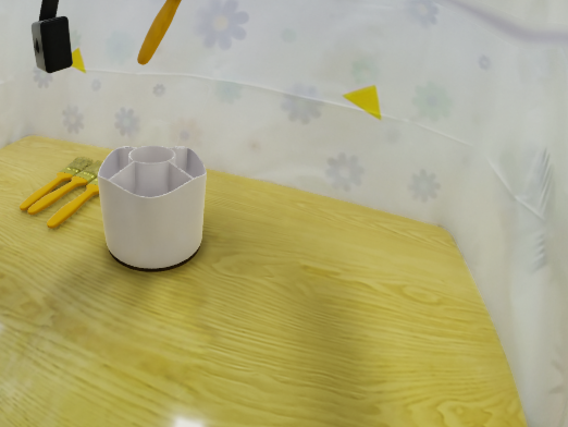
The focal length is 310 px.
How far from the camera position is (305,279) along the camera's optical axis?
0.37 m

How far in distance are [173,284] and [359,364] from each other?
20.9cm

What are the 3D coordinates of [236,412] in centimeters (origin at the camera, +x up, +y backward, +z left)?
(-15.8, -21.1, 3.5)

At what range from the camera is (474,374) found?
27.6 centimetres

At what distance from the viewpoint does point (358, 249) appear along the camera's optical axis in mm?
441

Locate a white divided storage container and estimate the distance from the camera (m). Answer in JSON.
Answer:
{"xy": [146, 228], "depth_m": 0.288}

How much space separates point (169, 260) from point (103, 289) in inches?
3.12

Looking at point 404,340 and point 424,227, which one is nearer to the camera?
point 404,340

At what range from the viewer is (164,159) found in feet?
1.11

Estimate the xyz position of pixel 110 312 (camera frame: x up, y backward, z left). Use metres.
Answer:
(-0.096, -0.261, 0.168)

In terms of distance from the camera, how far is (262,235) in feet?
1.39

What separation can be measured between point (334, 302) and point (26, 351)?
325 millimetres

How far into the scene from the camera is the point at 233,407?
214mm

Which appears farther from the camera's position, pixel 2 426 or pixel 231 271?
pixel 231 271

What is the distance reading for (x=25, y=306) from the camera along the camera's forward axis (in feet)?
0.75

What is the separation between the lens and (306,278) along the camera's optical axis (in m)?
0.37

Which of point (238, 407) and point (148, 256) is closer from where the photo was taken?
point (238, 407)

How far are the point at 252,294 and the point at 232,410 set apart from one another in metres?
0.14
